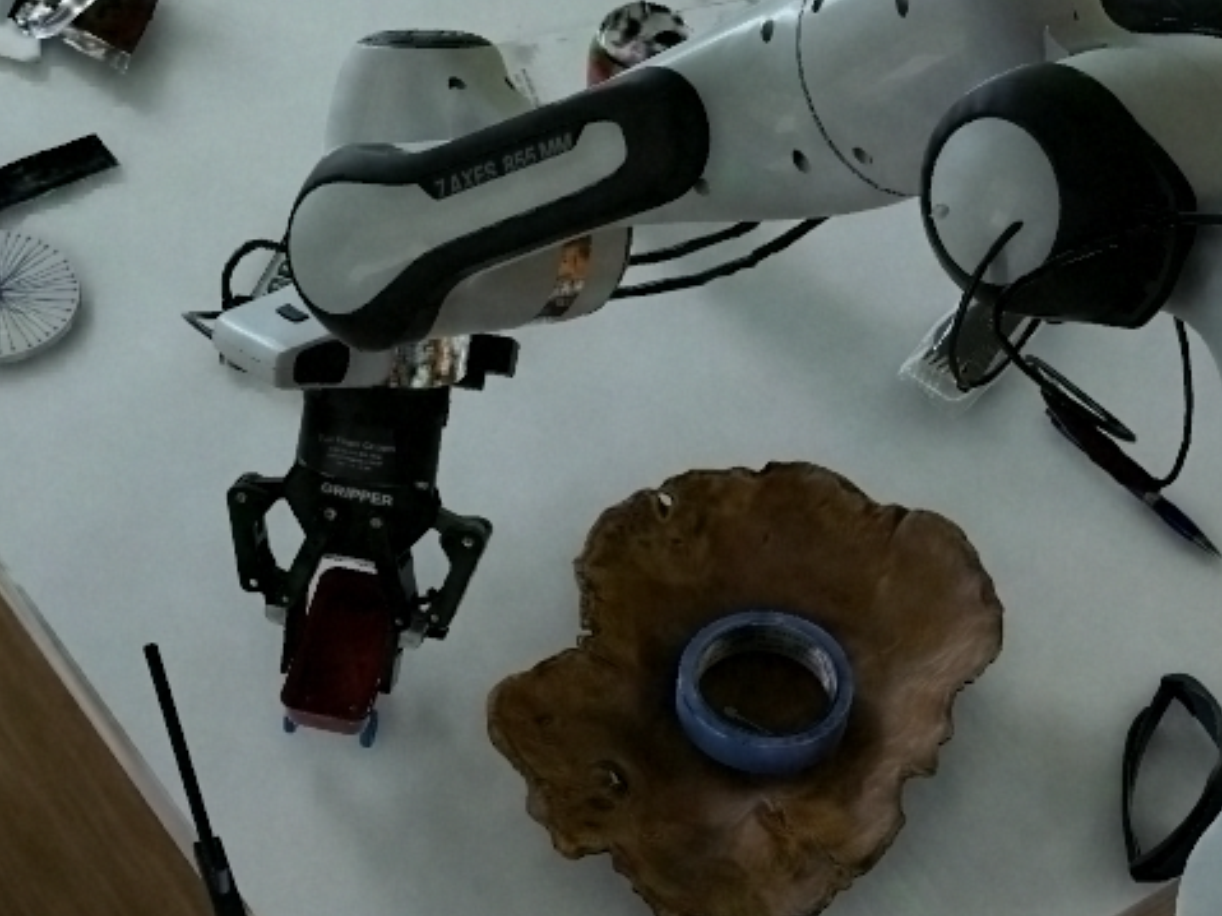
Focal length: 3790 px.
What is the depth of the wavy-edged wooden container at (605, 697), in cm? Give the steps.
Real size ~ 21.7 cm
Edge pixels: (574, 579), (905, 783)
Apparent size = sqrt((905 - 574)**2 + (783 - 579)**2) = 389 px
Depth = focal length * real size / apparent size = 3790 * 21.7 / 389 = 211.4 cm
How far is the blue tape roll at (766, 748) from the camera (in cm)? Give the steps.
Real size ~ 9.6 cm
Edge pixels: (676, 692), (852, 692)
Apparent size = 852 - 676 = 176 px
Depth = focal length * real size / apparent size = 3790 * 9.6 / 176 = 206.7 cm
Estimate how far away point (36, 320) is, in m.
2.227
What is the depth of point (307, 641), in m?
2.048
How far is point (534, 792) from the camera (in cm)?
198.1
